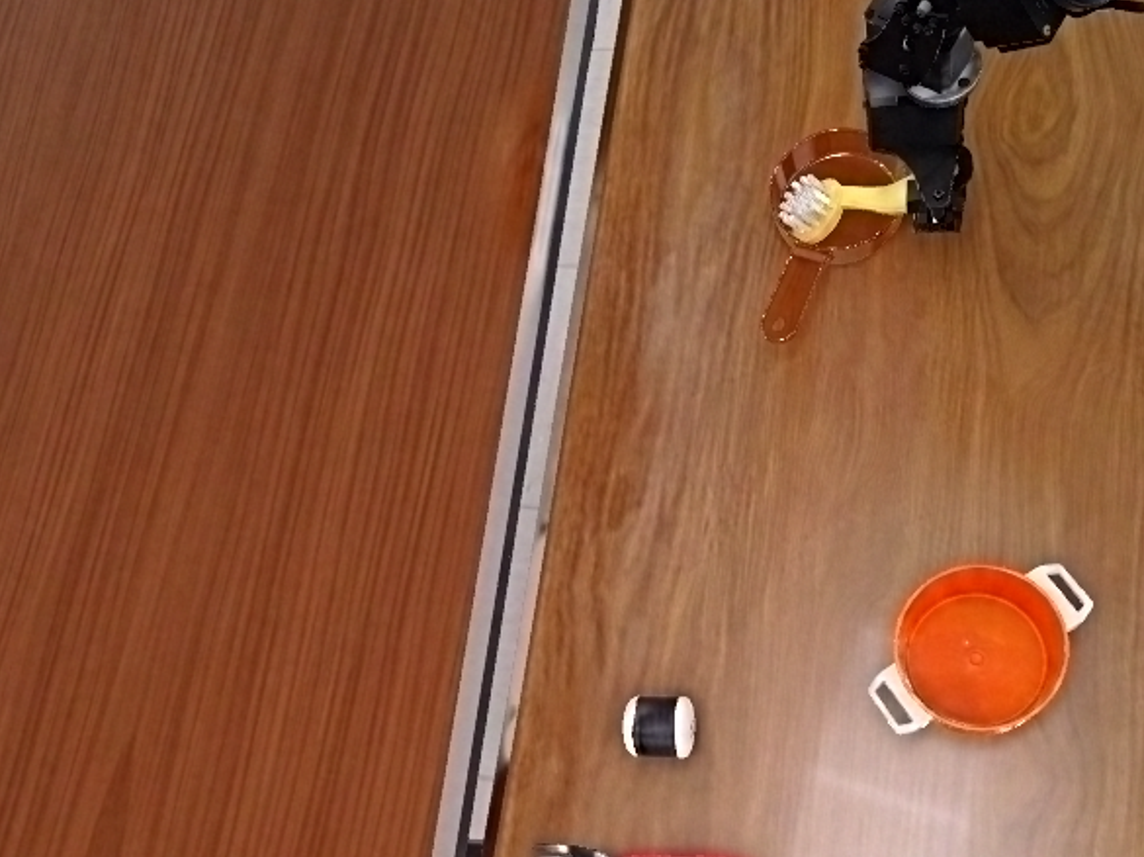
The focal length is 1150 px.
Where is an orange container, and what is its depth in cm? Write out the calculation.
Pixel: (988, 648)
Opposite edges: (980, 563), (980, 735)
Size in the image = 735 - 563 = 172 px
Real size ≈ 8.8 cm
Distance from the camera = focal length * real size / size in the image = 1150 * 8.8 / 172 = 58.8 cm
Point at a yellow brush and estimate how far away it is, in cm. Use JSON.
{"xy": [820, 202], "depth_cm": 68.4}
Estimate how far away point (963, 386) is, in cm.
66.4
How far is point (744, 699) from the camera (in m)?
0.64
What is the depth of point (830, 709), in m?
0.63
